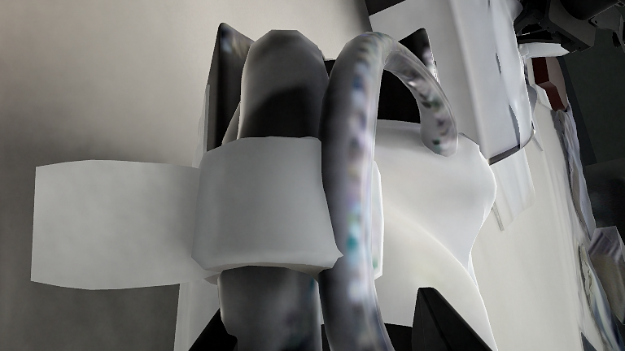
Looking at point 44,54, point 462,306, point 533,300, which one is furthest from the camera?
point 533,300

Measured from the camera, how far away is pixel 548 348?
1.016 meters

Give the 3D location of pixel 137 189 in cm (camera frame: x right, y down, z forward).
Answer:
(-2.6, 0.2, 8.4)

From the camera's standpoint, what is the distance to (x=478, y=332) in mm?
141

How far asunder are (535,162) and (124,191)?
4.572 ft

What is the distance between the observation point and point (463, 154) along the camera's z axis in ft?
0.573

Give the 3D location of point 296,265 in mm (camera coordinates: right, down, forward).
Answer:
(-2, 13, 79)

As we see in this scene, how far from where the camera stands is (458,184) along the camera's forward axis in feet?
0.546

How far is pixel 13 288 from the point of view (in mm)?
217

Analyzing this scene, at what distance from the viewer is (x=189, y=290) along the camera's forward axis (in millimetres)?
178

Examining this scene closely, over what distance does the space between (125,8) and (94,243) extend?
0.254 meters

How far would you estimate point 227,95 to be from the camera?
18.6 cm

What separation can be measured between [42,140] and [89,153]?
24 mm

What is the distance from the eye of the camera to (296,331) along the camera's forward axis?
8.3 cm

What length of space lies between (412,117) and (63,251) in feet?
0.458

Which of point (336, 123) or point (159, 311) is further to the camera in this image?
point (159, 311)

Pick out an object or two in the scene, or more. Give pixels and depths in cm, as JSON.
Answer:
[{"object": "crumpled plastic bags", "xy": [566, 127], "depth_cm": 189.0}, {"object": "crumpled plastic packaging", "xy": [597, 307], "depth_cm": 162.2}]

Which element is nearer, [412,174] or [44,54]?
[412,174]
